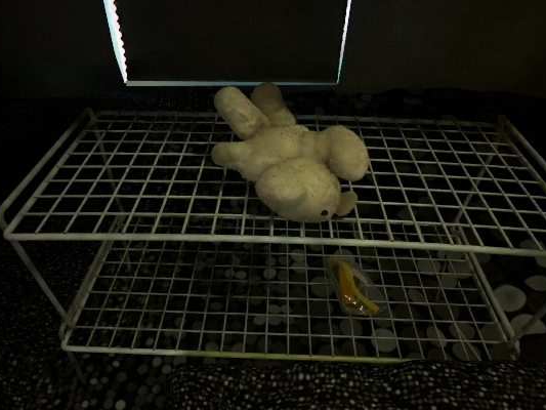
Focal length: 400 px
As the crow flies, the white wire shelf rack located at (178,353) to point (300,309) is 278mm.
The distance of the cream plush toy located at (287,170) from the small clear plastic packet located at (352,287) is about 193mm.
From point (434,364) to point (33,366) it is 559mm.
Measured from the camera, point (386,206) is 967mm away.
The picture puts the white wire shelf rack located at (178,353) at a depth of 484mm.
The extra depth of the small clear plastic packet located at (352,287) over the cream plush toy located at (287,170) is 120mm.
